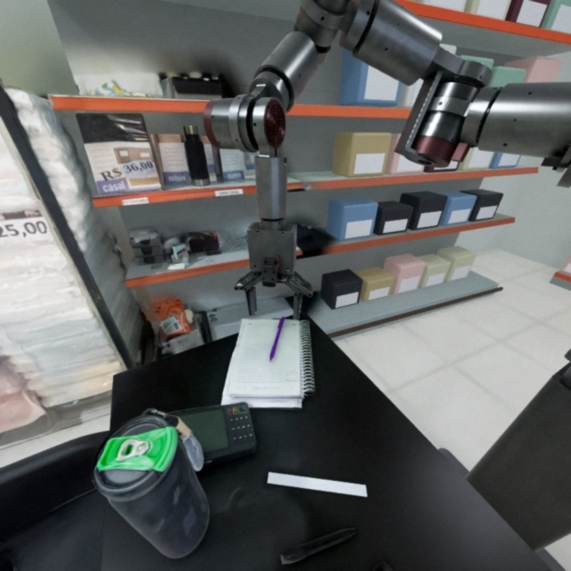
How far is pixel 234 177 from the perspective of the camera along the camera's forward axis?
3.742 feet

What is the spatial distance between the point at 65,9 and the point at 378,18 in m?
1.129

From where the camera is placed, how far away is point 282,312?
1.701 m

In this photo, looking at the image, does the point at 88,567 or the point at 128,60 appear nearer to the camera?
the point at 88,567

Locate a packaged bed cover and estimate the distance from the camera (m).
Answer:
(119, 153), 0.884 m

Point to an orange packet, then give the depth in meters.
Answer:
[171,325], 1.321 meters

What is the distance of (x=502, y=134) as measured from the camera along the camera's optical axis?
1.388 feet

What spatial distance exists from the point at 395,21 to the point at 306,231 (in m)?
1.095

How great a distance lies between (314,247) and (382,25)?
1.008 meters

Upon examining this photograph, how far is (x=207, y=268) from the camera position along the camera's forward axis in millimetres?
1196

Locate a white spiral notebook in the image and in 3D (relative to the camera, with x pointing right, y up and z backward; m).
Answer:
(241, 380), at (-0.085, -0.183, -0.479)

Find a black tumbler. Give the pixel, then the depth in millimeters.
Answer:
[183, 512], 254 millimeters

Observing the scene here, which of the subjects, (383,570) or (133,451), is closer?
(133,451)

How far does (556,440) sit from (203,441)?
2.089 feet

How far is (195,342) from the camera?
137.1 cm

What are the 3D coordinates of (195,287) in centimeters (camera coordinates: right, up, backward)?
(-57.3, -1.2, -157.7)

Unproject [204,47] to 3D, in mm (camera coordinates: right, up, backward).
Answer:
(-334, 977, -1019)

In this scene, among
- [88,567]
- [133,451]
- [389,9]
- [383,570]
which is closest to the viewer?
[133,451]

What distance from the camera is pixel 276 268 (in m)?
0.445

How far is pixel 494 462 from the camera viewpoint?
58.1cm

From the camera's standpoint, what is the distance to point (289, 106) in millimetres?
422
